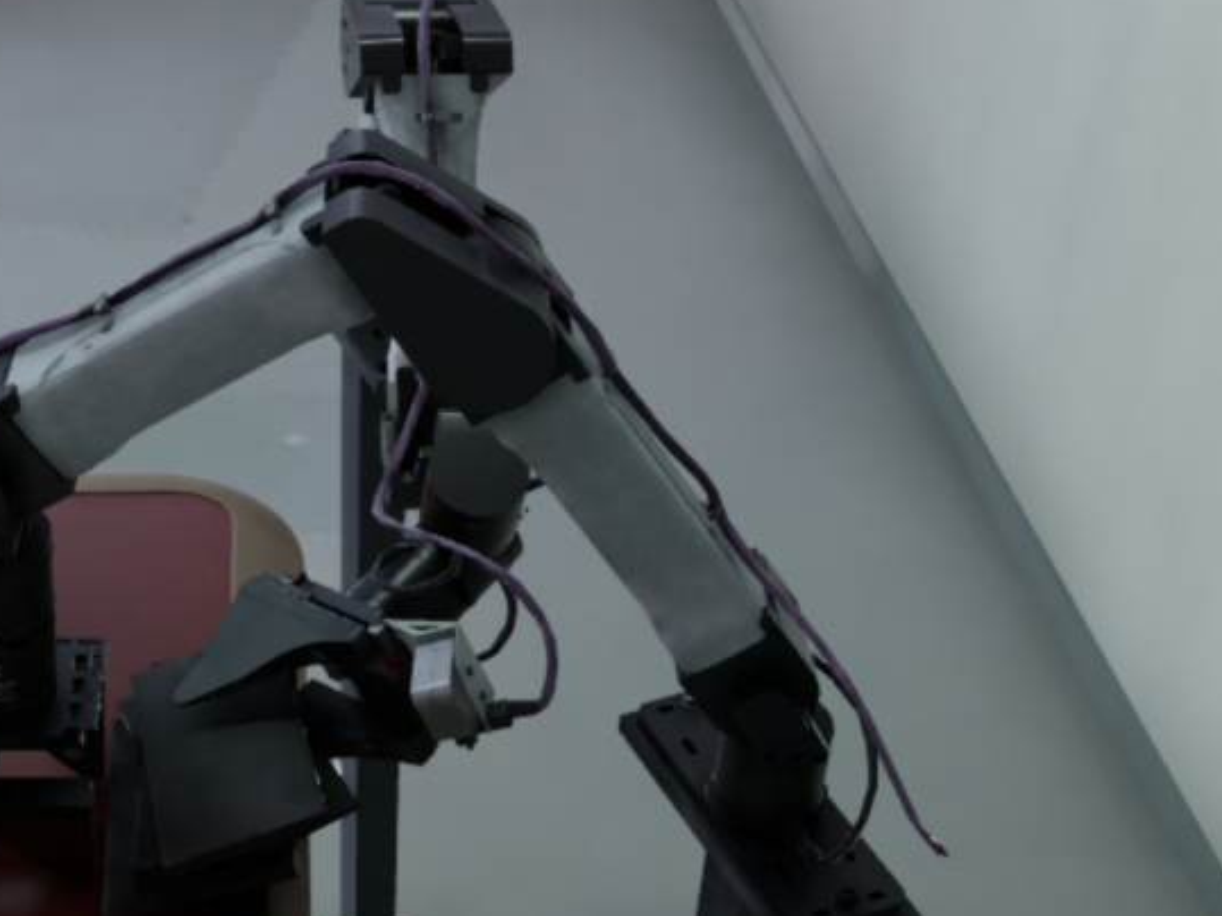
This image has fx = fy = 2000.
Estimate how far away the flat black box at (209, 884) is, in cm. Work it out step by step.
Real size ≈ 9.0 cm
Opposite edges: (133, 900), (298, 866)
Apparent size = √((298 - 133)² + (900 - 866)²) = 168 px
Distance from the camera = focal length · real size / apparent size = 2000 · 9.0 / 168 = 107.1 cm
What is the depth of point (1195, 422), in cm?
225.9
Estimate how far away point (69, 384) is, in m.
0.927
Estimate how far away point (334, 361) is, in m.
3.066
